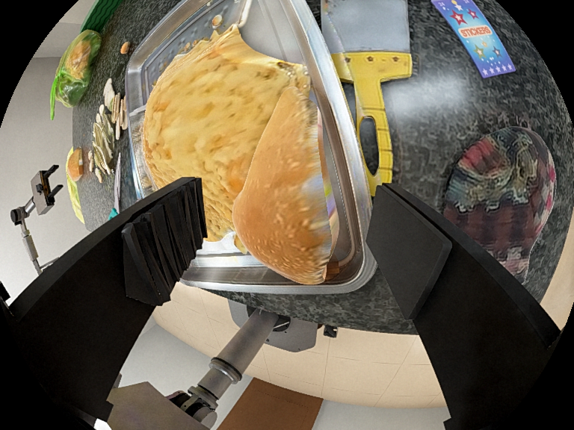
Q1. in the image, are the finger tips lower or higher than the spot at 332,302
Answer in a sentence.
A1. In the image, the finger tips appear higher than the spot at 332,302.

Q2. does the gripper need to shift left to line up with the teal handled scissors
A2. Yes.

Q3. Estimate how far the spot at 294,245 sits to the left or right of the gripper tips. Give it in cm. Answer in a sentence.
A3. With respect to the gripper tips, the lateral displacement of the spot at 294,245 is 0.4 centimetres right.

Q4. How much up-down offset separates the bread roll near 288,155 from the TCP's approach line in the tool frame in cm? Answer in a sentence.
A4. The up/down move of the end effector in its own frame that lines it up with the bread roll near 288,155 is 1.6 centimetres up.

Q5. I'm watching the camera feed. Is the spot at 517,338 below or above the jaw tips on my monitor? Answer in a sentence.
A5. In the 2D image, the spot at 517,338 is below the jaw tips.

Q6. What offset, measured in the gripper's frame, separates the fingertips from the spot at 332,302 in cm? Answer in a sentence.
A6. To touch the spot at 332,302, the robot must shift its gripper 4.6 centimetres right, 13.7 centimetres down and 7.2 centimetres forward.

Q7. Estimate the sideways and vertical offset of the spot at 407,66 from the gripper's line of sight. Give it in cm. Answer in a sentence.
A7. To face the spot at 407,66 head-on, the hand should translate 8.9 centimetres right and 9.1 centimetres up.

